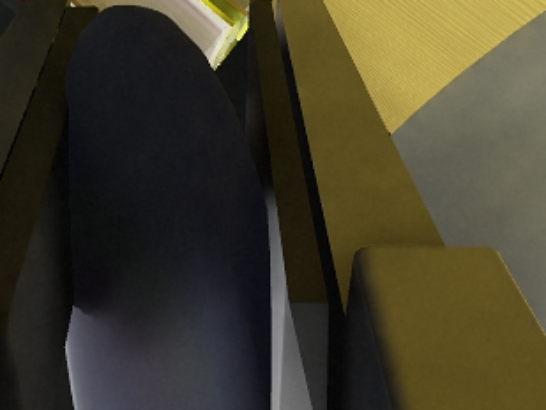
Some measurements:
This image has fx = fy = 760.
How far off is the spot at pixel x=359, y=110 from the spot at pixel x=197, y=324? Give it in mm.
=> My estimate is 20 millimetres.
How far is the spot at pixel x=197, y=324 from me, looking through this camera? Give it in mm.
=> Looks like 48 millimetres.
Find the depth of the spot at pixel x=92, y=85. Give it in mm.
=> It's roughly 52 millimetres from the lens.
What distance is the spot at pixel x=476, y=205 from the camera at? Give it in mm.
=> 72 millimetres or so.
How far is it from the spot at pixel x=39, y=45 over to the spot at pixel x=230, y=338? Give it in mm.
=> roughly 31 millimetres
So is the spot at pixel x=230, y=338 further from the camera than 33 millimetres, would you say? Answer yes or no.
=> yes
